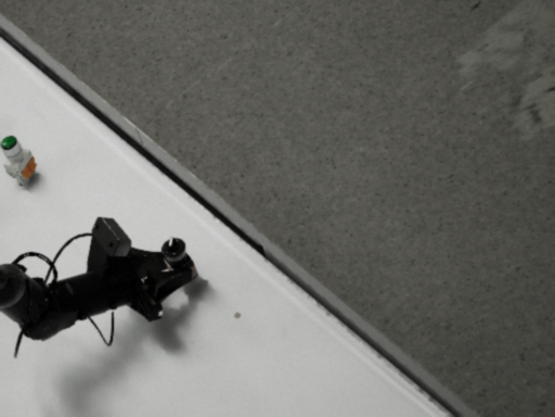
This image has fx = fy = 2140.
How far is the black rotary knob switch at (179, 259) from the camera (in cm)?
285.3
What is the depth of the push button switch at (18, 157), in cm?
299.6
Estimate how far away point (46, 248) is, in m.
2.982
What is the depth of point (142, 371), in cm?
280.5
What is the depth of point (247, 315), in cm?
282.9
